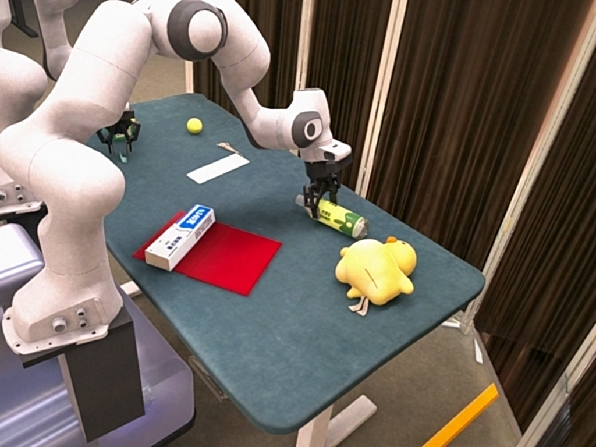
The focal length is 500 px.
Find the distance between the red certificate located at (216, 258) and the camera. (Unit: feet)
4.0
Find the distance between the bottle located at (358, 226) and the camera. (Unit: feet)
4.3
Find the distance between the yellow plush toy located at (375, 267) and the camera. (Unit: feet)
3.7
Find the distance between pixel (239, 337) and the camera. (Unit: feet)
3.4
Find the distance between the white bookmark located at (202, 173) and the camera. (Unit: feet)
5.1
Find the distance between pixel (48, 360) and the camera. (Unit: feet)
4.0
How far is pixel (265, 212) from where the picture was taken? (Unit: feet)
4.6
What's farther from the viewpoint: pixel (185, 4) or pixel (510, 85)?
pixel (510, 85)
